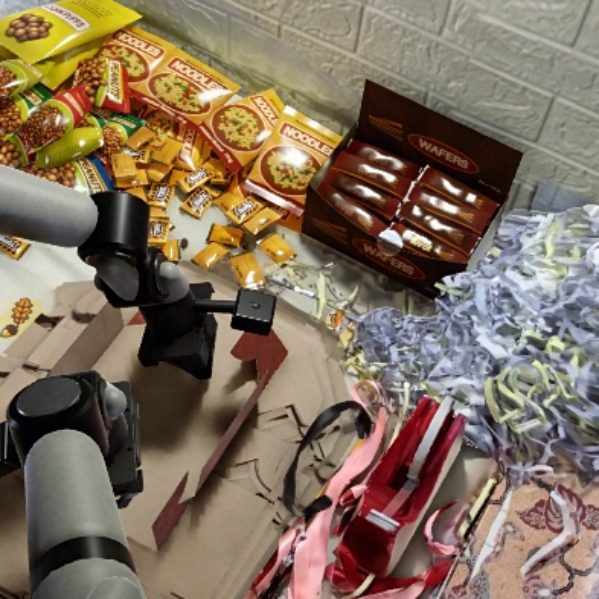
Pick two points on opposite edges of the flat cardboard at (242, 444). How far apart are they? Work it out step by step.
Real size ≈ 32.8 cm
Edges: (155, 591), (304, 341)
Apparent size = √((304 - 155)² + (591 - 341)²) = 291 px
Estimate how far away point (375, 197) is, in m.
1.302
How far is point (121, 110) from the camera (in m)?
1.354
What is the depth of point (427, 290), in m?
1.295
